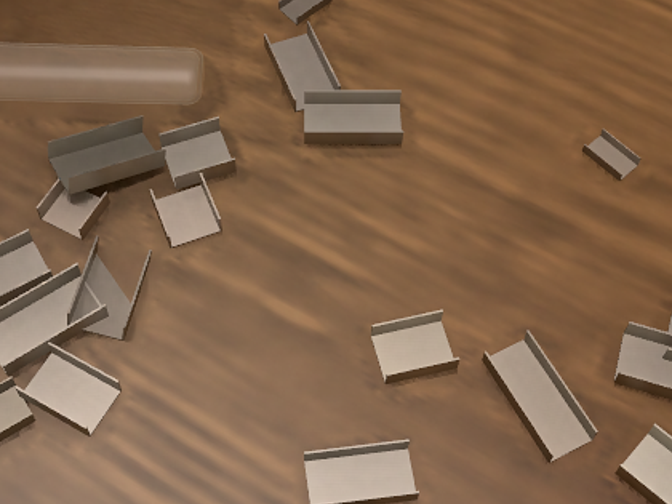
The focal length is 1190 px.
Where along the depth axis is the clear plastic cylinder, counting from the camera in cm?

Approx. 26.7 centimeters

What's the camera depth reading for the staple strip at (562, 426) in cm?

Approx. 23.1 centimeters

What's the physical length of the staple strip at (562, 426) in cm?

Approx. 2.4 centimeters

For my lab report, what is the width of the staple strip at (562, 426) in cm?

Approx. 1.1 centimeters

